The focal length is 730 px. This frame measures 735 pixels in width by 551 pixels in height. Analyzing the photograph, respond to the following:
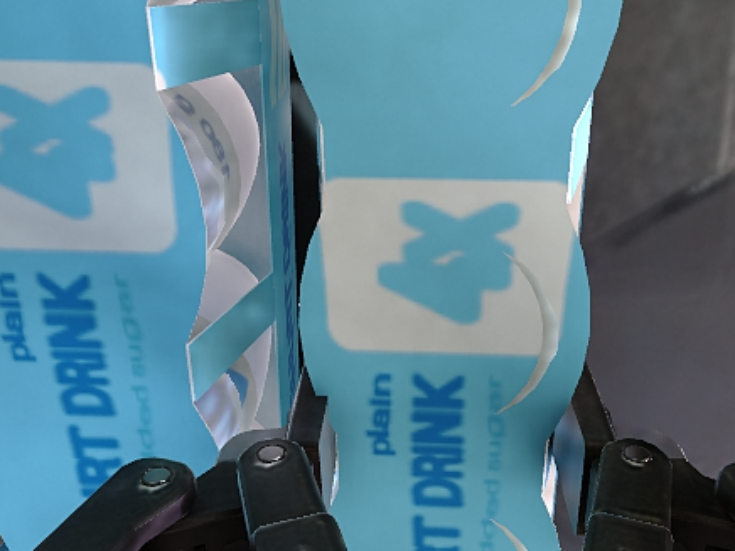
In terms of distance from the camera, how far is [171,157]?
0.13m

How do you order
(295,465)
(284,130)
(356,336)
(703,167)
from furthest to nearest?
(703,167) > (284,130) > (356,336) > (295,465)

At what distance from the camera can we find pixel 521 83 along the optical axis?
0.12 metres

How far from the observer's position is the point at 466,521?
0.16m

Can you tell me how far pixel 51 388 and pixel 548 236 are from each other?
10.5 centimetres

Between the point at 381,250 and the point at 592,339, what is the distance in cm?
15.4

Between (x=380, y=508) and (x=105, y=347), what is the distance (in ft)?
0.22

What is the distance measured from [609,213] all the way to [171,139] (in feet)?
0.53

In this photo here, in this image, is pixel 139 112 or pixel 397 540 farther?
pixel 397 540

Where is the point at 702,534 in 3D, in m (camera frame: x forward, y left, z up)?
(0.115, -0.055, -0.042)

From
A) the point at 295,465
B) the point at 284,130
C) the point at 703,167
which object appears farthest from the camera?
the point at 703,167

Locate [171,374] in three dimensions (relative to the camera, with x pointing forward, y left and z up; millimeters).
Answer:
(151, 40, -20)

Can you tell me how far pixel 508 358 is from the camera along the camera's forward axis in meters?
0.14

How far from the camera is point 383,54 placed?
0.12 m

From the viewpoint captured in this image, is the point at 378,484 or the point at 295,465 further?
the point at 378,484

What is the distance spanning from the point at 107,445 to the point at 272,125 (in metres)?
0.08

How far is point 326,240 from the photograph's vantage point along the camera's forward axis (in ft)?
0.45

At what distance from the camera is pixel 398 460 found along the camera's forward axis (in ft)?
0.50

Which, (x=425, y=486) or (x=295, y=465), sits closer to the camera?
(x=295, y=465)

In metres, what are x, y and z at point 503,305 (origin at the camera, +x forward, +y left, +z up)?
(0.136, -0.026, -0.006)

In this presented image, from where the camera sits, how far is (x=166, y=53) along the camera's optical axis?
13.0 cm

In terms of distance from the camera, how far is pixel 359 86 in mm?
125

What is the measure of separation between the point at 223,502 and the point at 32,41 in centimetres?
8.4
